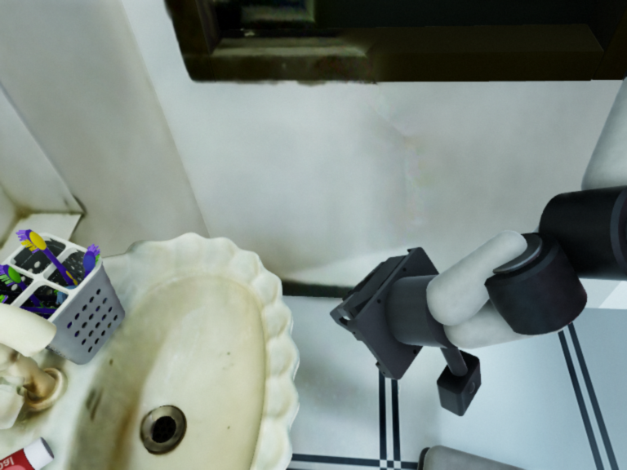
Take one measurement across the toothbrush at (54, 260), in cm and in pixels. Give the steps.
Actual size ≈ 9.4 cm
Endpoints: (19, 230), (76, 279)
Size in the image = sqrt((76 - 19)^2 + (279 - 230)^2) = 75 px
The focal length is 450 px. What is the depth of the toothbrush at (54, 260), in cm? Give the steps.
Depth = focal length * actual size / size in the image = 450 * 9.4 / 75 = 56.4 cm
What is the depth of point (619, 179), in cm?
30.7
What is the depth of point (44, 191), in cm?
71.6
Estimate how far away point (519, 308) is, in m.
0.298
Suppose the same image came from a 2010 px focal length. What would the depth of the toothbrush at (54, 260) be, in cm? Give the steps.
Depth = focal length * actual size / size in the image = 2010 * 9.4 / 75 = 251.9 cm
